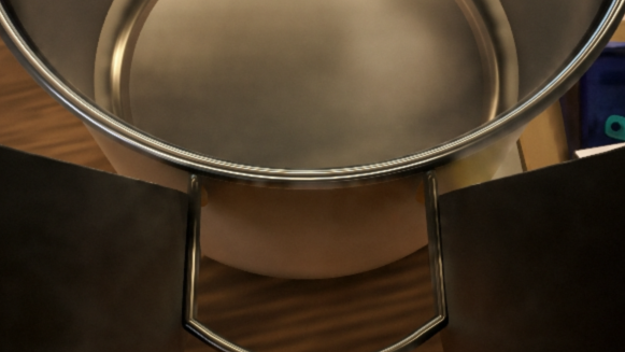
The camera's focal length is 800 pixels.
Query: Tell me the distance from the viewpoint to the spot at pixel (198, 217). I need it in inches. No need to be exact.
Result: around 4 inches
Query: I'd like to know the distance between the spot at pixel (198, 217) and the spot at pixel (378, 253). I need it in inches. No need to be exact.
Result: around 2 inches
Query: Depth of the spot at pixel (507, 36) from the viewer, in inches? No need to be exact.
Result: around 7 inches
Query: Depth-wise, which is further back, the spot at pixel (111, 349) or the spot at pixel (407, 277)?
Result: the spot at pixel (407, 277)
